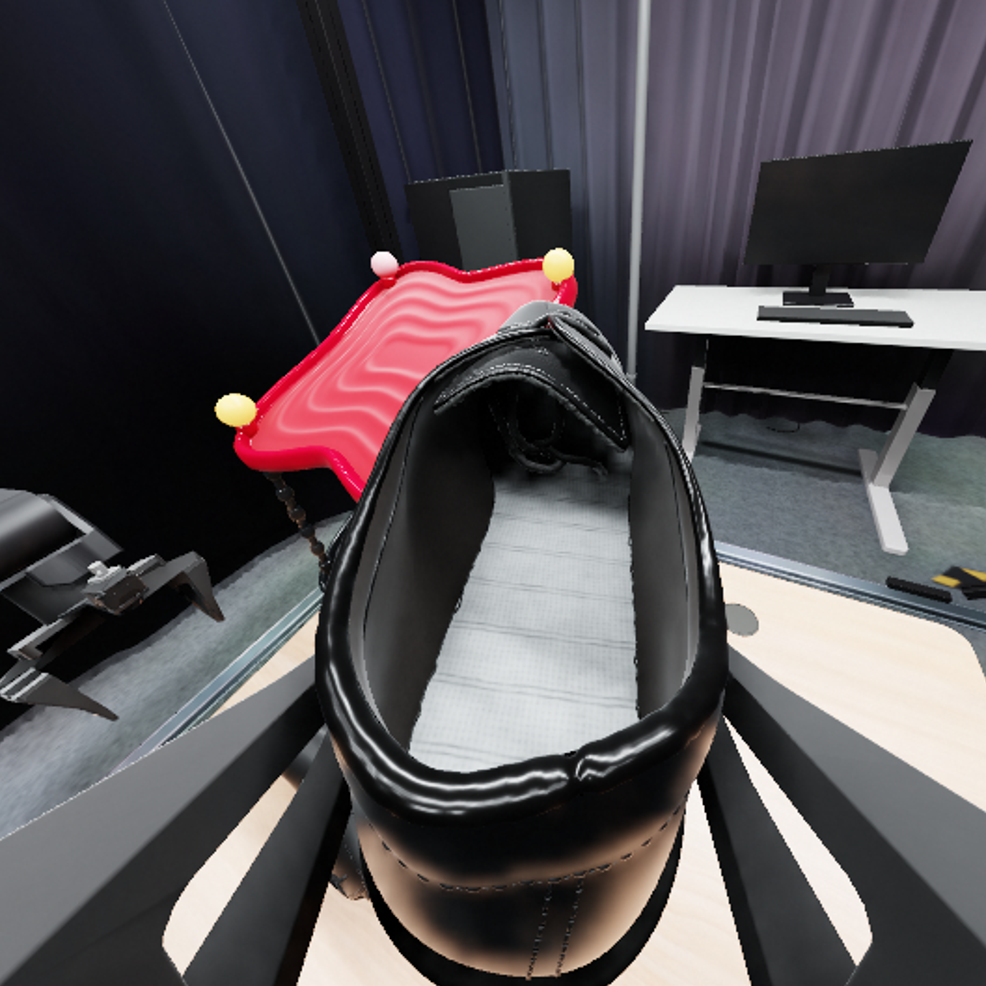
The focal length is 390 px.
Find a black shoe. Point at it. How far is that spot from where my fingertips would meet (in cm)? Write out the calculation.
Where the fingertips would meet: at (532, 628), depth ≈ 10.4 cm
Black shoe: at (463, 612), depth ≈ 12.3 cm
Ahead = object depth - fingertip depth = 12.3 - 10.4 = 1.9 cm
Right of the fingertips ≈ -2.2 cm
Down from the fingertips ≈ 0.5 cm
Straight-line distance = sqrt(ahead^2 + right^2 + down^2) = sqrt(1.9^2 + (-2.2)^2 + 0.5^2) = 2.9 cm
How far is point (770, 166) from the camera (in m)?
1.330
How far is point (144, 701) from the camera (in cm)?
116.7
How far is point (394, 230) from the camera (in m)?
1.354
